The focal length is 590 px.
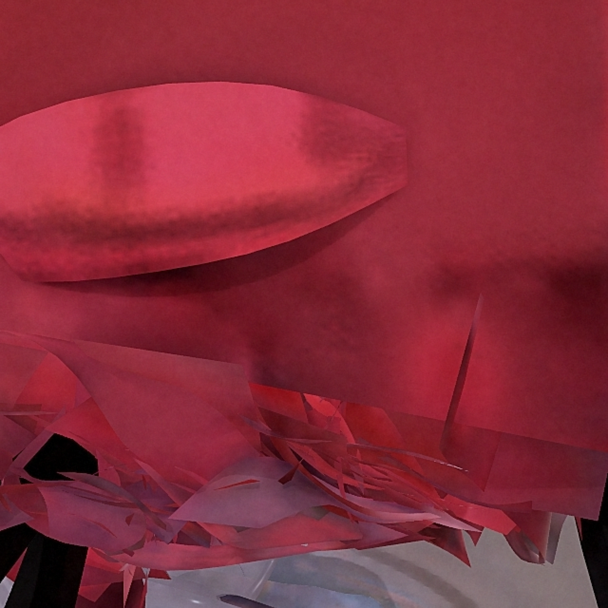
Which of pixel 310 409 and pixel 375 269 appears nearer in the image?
pixel 375 269

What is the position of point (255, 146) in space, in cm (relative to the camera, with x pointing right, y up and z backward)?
(-0.6, 1.8, -7.0)

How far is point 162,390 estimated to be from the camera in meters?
0.08

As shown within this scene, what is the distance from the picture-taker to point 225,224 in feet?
0.23

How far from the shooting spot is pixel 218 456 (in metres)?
0.11

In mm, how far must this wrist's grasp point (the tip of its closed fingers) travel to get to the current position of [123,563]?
54

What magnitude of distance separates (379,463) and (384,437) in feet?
0.04

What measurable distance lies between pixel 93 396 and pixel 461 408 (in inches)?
1.80

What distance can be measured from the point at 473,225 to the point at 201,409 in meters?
0.04

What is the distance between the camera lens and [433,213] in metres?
0.08

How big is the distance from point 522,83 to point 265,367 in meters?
0.05

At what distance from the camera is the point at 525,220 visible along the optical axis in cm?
7.7

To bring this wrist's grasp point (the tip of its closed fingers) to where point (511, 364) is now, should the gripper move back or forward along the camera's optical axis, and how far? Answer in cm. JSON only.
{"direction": "back", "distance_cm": 3.5}

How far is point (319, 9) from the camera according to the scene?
7.5 cm

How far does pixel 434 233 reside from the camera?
0.08 m

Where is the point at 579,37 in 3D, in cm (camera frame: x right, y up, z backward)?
(3.6, 3.4, -7.6)

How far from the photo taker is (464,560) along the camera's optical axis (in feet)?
0.50

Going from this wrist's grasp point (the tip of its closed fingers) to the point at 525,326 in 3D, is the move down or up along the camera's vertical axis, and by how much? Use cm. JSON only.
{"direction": "up", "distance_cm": 2.1}

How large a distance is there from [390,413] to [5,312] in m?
0.06

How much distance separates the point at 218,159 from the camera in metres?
0.07

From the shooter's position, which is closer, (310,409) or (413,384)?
(413,384)

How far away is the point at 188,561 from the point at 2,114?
7.7cm

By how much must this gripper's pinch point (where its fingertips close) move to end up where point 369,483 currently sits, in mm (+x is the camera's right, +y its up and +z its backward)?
(7, -12, -6)

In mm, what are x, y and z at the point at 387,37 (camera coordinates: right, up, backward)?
(11, 34, -75)
